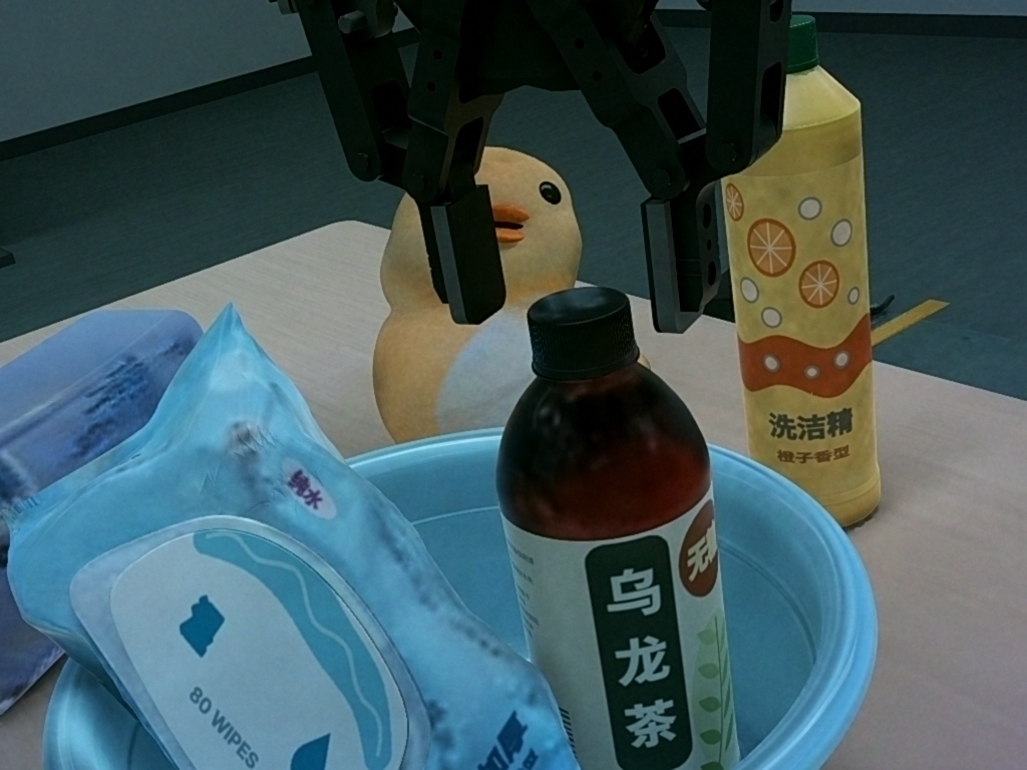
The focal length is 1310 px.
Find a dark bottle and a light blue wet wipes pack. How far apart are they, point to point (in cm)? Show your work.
Dark bottle: at (638, 522), depth ≈ 37.1 cm
Light blue wet wipes pack: at (307, 659), depth ≈ 38.9 cm
Offset in the image plane ≈ 10.5 cm
Depth offset = 38.9 − 37.1 = 1.8 cm
Total distance = √(offset in the image plane² + depth offset²) = √(10.5² + 1.8²) = 10.7 cm
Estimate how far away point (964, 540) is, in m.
0.581
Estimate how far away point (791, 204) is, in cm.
54.1
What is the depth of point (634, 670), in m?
0.391
